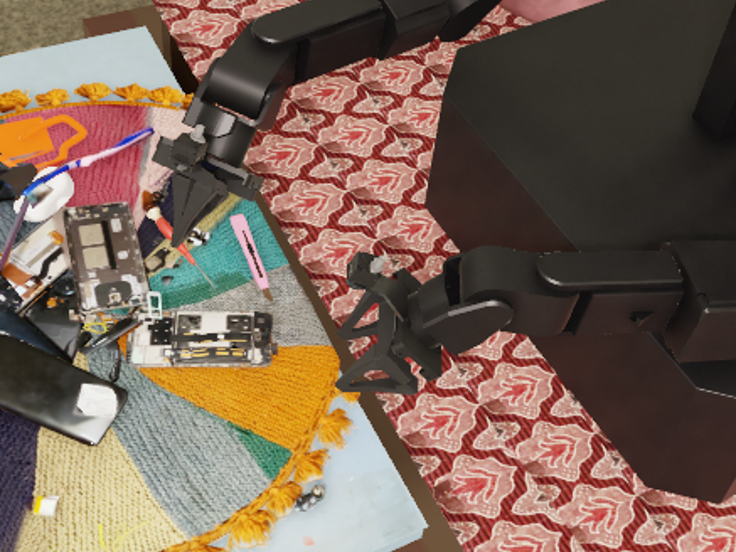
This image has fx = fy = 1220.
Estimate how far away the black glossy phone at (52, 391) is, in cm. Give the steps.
Physical size ≈ 7.1 cm
Opposite edges: (37, 424), (66, 362)
Size in the image = √((66 - 37)² + (424 - 362)²) = 68 px
Depth = focal length × physical size / size in the image = 1220 × 7.1 / 68 = 127.4 cm
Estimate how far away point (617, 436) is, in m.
1.421
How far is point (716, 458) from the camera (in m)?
1.341
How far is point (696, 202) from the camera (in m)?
1.429
